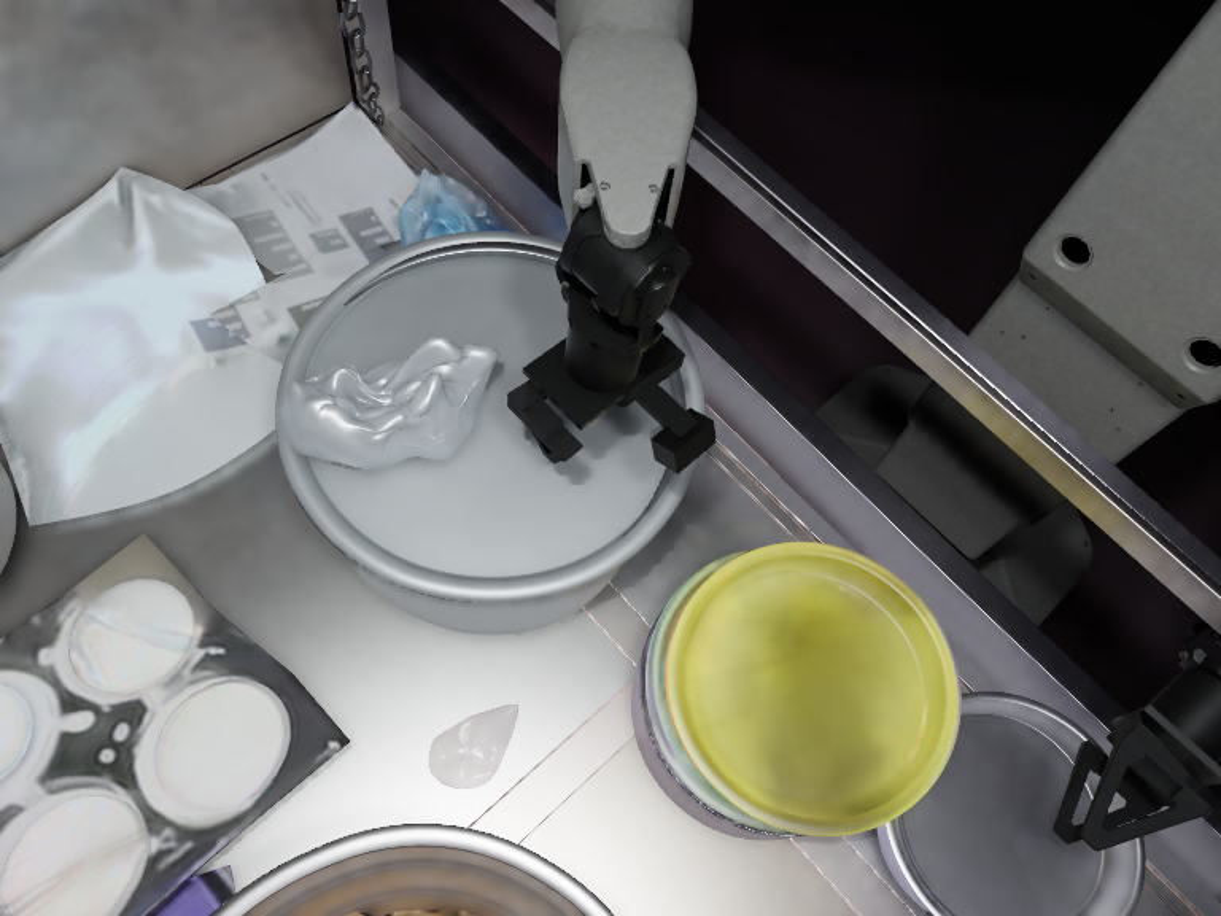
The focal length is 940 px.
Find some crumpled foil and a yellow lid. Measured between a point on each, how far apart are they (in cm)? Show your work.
Crumpled foil: at (412, 407), depth ≈ 78.3 cm
Yellow lid: at (816, 628), depth ≈ 86.0 cm
Difference in the image plane ≈ 40.5 cm
Depth difference = 86.0 - 78.3 = 7.7 cm
Distance = sqrt(difference in the image plane^2 + depth difference^2) = sqrt(40.5^2 + 7.7^2) = 41.2 cm
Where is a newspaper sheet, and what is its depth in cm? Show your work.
Position in the image: (274, 220)
Edge pixels: (245, 240), (401, 157)
Apparent size = sqrt((401 - 245)^2 + (240 - 157)^2) = 177 px
True size ≈ 22.0 cm
Depth = focal length * true size / apparent size = 940 * 22.0 / 177 = 116.8 cm
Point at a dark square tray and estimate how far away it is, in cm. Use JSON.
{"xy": [64, 738], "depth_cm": 83.9}
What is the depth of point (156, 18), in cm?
97.3
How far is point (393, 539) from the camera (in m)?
0.80
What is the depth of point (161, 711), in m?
0.86
